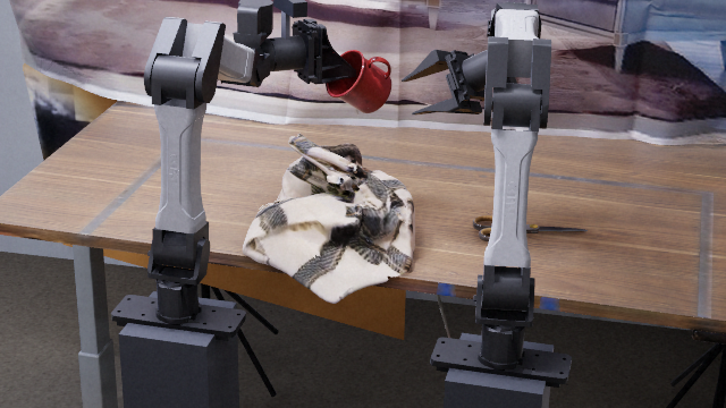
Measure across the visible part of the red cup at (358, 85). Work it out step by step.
Physical size ≈ 9.6 cm
Edge pixels: (349, 105), (374, 56)
Size in the image = √((374 - 349)² + (105 - 56)²) = 55 px
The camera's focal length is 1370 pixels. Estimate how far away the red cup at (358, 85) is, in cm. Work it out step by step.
Distance = focal length · physical size / size in the image = 1370 · 9.6 / 55 = 239.1 cm
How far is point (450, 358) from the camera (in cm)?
199.2
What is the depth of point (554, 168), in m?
2.65
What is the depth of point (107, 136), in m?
2.77
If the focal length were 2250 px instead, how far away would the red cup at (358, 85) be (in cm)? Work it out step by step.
Distance = focal length · physical size / size in the image = 2250 · 9.6 / 55 = 392.7 cm
